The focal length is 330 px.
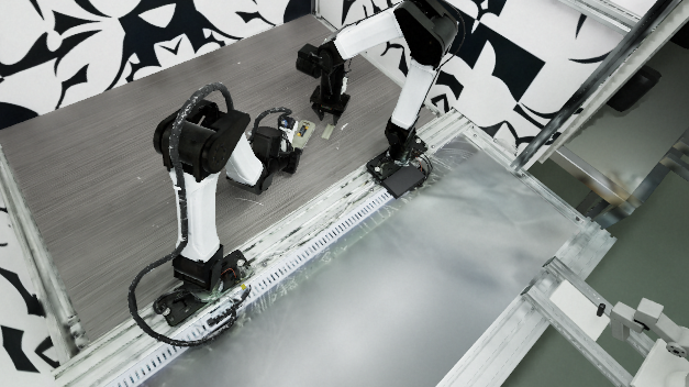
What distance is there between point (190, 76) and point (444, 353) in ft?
3.67

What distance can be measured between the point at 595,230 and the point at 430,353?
1.982ft

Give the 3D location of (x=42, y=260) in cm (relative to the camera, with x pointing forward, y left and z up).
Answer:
(80.3, 73.5, -16.2)

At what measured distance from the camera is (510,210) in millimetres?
943

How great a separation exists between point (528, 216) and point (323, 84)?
0.67 meters

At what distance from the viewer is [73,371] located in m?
0.66

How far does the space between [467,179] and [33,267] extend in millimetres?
1154

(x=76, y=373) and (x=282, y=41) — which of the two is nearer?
(x=76, y=373)

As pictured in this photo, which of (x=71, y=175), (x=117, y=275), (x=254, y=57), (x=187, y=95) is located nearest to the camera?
(x=117, y=275)

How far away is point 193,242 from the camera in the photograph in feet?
1.94

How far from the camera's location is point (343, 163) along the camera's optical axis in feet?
3.22

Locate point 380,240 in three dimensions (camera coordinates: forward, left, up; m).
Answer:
(0.861, -0.094, -0.121)

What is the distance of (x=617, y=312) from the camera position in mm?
672

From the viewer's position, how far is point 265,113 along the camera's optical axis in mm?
727

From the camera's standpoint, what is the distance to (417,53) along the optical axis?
65.8 centimetres

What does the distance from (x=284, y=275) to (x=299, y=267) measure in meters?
0.04

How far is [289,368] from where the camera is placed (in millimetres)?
691

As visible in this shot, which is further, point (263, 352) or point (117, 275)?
point (117, 275)

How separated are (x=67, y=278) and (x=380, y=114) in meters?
0.94

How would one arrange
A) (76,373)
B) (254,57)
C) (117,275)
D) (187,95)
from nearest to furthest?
1. (76,373)
2. (117,275)
3. (187,95)
4. (254,57)

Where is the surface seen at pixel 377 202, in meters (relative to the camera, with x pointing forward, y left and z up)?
(0.920, -0.091, -0.026)

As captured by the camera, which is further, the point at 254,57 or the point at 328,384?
the point at 254,57

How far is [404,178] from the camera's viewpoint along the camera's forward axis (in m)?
0.95
